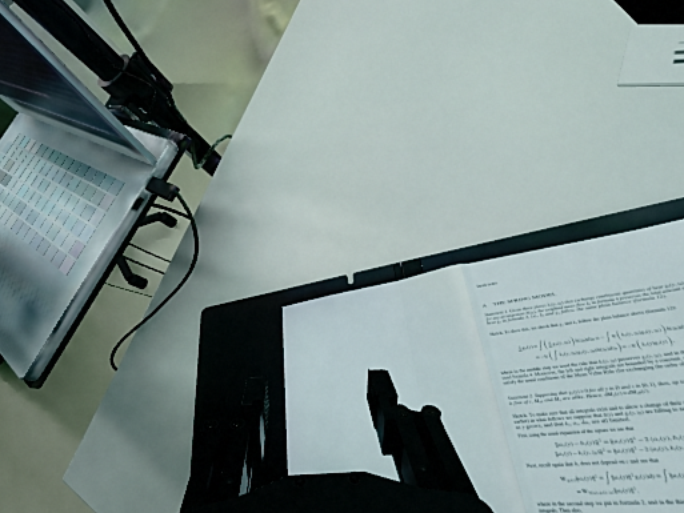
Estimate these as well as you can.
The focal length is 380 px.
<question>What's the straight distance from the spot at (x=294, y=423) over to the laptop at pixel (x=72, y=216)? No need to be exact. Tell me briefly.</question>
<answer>Roughly 12 in.</answer>
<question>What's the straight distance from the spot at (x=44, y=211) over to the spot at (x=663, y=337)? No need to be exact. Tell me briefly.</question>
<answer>Roughly 23 in.</answer>
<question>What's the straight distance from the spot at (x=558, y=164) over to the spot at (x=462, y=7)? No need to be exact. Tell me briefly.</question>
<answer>Roughly 10 in.</answer>
